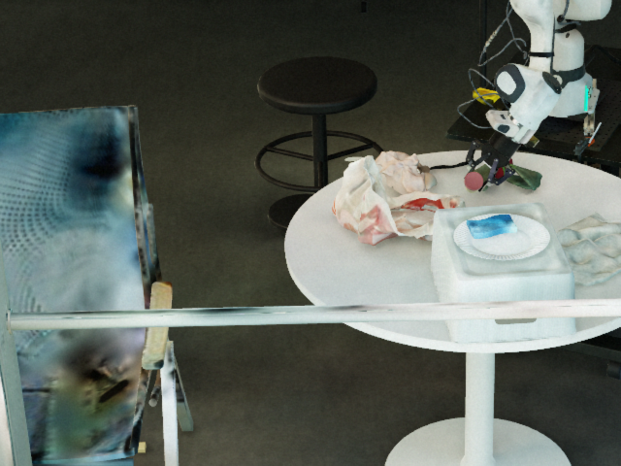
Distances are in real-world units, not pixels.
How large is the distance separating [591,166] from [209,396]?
4.359 ft

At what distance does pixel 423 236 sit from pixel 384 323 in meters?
0.396

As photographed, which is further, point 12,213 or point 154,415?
point 154,415

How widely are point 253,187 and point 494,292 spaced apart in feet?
8.223

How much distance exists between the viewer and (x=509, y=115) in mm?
4264

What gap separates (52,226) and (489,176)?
119.3cm

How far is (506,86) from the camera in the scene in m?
4.262

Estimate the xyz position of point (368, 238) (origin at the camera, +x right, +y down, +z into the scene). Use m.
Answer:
(0.146, 0.013, 4.191)

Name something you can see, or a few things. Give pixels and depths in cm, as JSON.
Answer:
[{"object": "crumpled bag", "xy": [410, 179], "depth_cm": 441.5}, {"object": "white plate", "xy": [508, 245], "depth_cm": 389.2}]

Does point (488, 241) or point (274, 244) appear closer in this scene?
point (488, 241)

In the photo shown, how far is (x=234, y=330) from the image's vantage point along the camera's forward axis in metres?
5.304

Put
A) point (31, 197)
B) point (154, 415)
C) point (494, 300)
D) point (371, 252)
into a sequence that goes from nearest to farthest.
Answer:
point (494, 300) → point (371, 252) → point (31, 197) → point (154, 415)

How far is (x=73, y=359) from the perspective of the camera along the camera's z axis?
4.486 metres

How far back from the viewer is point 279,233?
19.211 feet

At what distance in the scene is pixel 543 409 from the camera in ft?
15.974

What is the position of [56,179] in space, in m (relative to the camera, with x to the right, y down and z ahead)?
(-0.689, -0.146, 4.508)

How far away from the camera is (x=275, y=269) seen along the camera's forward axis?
5636 millimetres

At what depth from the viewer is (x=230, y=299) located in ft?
17.955
